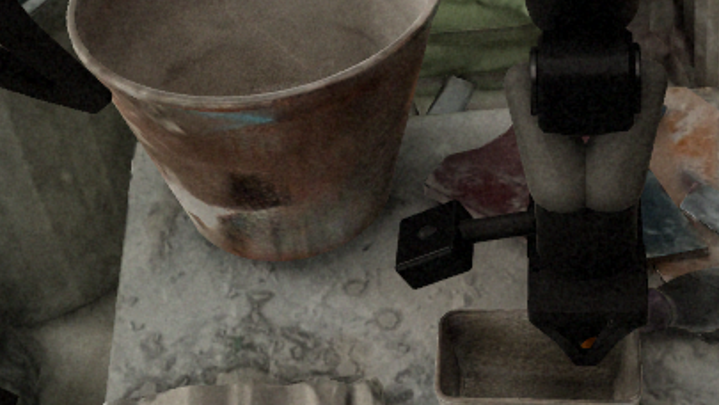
Q: distance between pixel (620, 41) and pixel (622, 240)? In cm, please. 11.2
Tell which is farther away: pixel (613, 45) or pixel (59, 297). pixel (59, 297)
Can you tell how far pixel (256, 9) is from the camera? In cm, please. 105.7
